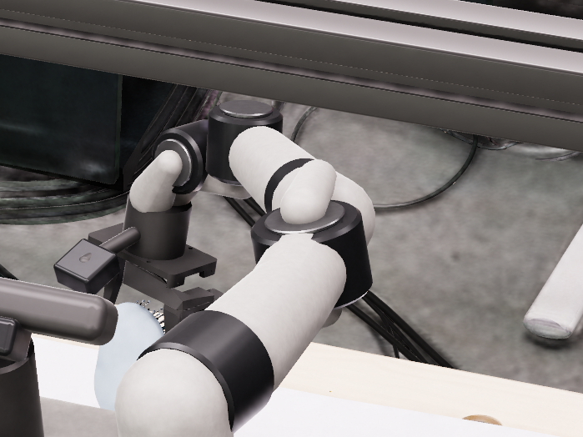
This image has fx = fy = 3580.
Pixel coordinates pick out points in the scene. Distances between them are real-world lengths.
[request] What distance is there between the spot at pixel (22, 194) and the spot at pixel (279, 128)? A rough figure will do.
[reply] approx. 1.9m
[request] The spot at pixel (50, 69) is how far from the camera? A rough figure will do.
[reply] approx. 4.8m
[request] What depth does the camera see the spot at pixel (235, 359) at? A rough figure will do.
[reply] approx. 2.6m
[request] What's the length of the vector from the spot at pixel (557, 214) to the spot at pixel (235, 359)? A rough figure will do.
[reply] approx. 2.3m
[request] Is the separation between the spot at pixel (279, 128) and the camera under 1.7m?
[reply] no
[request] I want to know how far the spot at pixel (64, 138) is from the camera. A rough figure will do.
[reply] approx. 4.8m
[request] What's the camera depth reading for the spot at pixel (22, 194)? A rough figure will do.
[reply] approx. 4.9m
